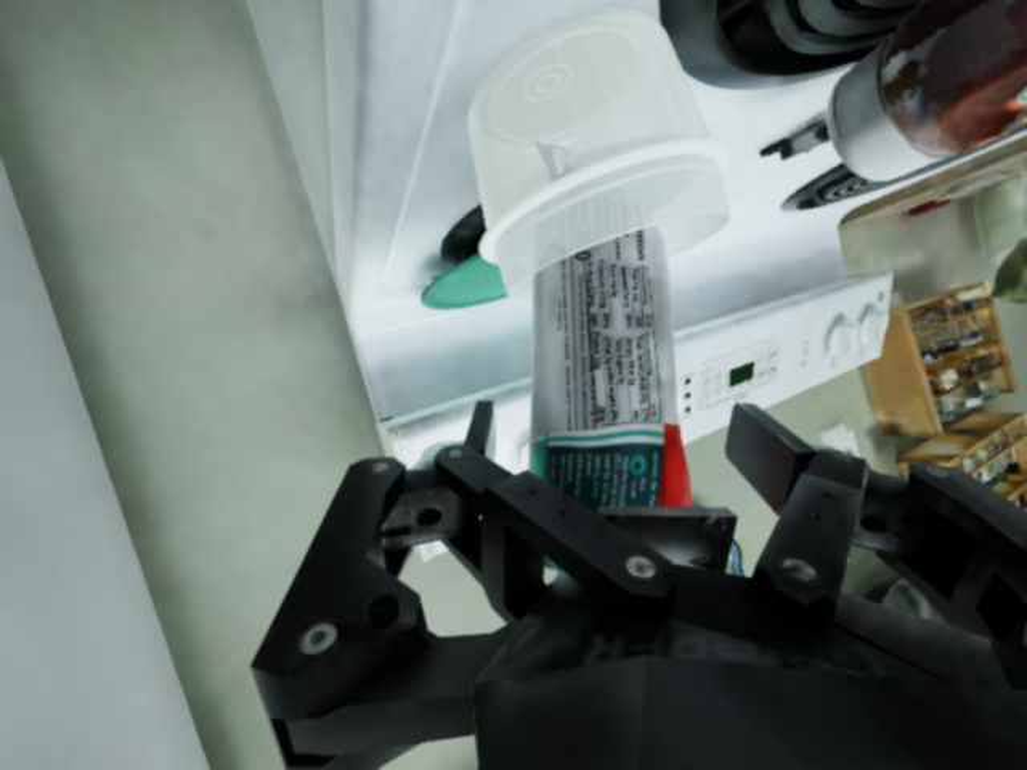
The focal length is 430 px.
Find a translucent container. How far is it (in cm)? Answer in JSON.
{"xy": [588, 174], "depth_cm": 12.0}
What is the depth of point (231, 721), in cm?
44.0
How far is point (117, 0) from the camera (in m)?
0.457
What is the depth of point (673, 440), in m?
0.132
